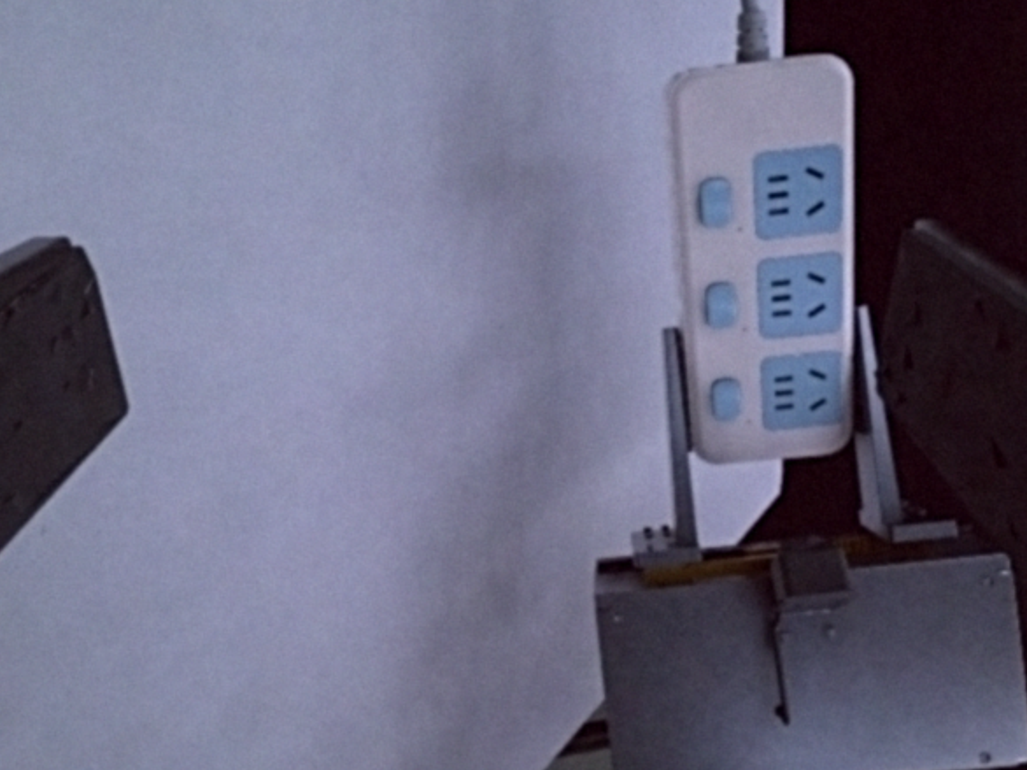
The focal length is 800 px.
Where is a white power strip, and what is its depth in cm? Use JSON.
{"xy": [770, 172], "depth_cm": 30.4}
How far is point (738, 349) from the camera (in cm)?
32.7
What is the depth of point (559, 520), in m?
0.432
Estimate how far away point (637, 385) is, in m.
0.492
